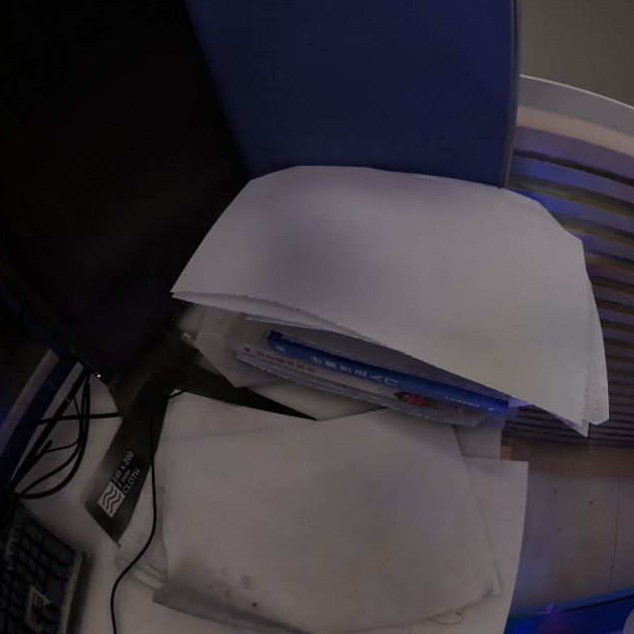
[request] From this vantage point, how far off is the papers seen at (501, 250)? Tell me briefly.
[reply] Around 26.4cm.
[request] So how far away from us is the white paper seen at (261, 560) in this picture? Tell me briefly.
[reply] Roughly 22.7cm from the viewpoint.
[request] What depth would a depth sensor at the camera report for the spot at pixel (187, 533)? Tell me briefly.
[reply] Roughly 24.4cm.
